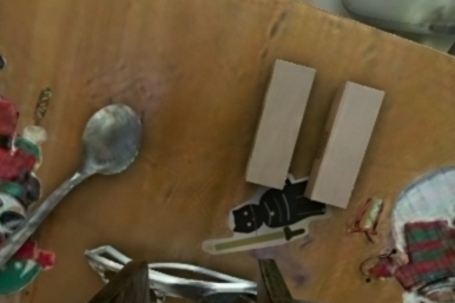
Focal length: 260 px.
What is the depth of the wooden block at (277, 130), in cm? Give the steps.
Real size ≈ 7.5 cm
Endpoints: (263, 185), (295, 63)
Size in the image = √((295 - 263)² + (185 - 63)²) = 126 px
Distance = focal length · real size / size in the image = 260 · 7.5 / 126 = 15.5 cm
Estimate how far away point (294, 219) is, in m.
0.183
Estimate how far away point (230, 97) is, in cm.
17.1
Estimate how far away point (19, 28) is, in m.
0.164
